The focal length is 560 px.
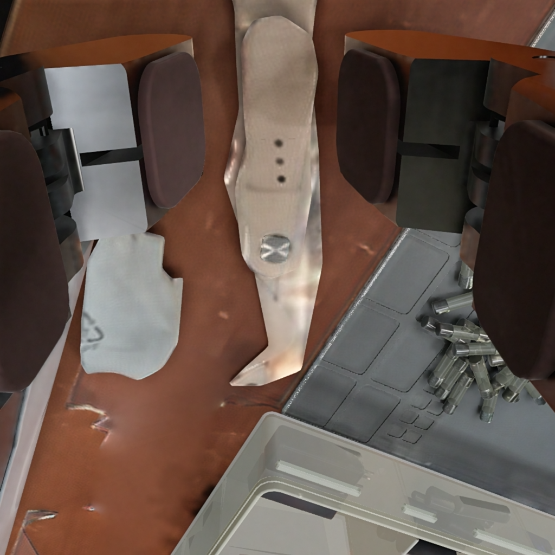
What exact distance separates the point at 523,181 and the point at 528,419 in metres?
0.20

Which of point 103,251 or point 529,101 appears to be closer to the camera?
point 529,101

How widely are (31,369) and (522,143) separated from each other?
0.07 m

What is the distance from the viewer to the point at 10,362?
6.6 centimetres

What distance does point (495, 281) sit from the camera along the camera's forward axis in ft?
0.25

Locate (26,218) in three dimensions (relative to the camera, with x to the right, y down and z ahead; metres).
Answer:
(-0.031, -0.007, 0.070)

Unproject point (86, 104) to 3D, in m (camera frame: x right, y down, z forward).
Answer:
(-0.034, -0.031, 0.101)

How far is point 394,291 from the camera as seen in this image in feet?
0.68

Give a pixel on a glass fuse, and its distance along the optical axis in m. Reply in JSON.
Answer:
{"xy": [452, 329], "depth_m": 0.205}

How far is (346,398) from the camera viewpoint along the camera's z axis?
233 millimetres

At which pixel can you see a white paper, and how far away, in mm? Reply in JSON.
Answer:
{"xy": [147, 309], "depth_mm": 196}

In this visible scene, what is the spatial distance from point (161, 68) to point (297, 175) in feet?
0.24

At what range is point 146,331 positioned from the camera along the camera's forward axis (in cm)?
20.0

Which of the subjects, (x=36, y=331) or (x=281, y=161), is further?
(x=281, y=161)

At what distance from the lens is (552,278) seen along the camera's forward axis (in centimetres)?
6.1

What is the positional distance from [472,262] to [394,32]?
0.07 m

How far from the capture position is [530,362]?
2.64 inches

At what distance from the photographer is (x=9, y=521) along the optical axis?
0.24 meters
